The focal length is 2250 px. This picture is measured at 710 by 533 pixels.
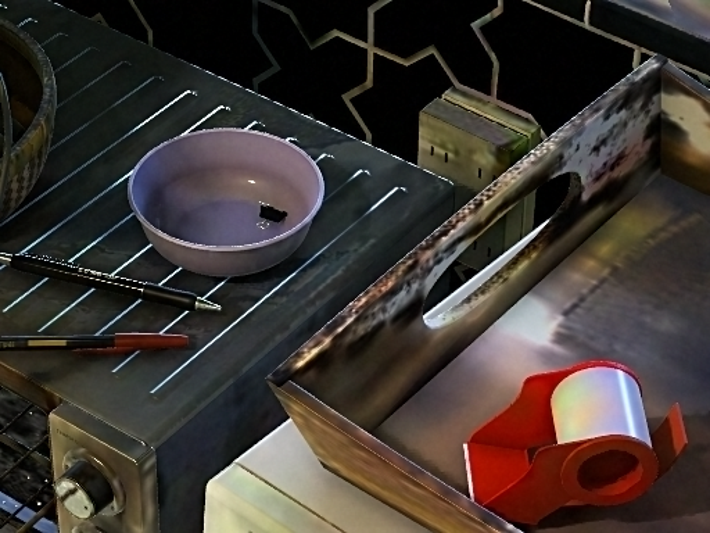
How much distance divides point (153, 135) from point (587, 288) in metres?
0.342

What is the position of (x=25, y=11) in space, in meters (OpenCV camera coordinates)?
(-0.230, -0.178, 1.568)

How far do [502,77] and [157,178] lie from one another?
0.926 feet

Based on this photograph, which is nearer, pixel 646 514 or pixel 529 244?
pixel 646 514

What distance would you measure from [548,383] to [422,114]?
18.19 inches

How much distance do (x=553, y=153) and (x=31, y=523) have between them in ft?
1.237

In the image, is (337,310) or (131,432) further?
(337,310)

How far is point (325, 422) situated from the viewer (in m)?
1.100

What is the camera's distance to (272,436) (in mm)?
1173

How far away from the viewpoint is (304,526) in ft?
3.685

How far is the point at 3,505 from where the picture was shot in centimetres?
145.4

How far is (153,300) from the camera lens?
132.6 cm

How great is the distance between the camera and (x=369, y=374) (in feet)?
3.803

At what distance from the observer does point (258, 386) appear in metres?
1.316

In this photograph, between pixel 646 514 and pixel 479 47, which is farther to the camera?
pixel 479 47

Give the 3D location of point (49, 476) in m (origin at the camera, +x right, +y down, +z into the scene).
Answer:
(-0.202, 0.138, 1.481)

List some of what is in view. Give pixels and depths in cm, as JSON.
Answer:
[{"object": "pen", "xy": [96, 278], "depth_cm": 133.3}, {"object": "small binder clip", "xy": [266, 211], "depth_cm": 138.4}, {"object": "lilac bowl", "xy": [192, 201], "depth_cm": 139.6}, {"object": "wire rack", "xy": [39, 515], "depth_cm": 132.9}, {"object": "packing tape holder", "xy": [585, 394], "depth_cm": 110.3}]

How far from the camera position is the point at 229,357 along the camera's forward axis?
1.296 metres
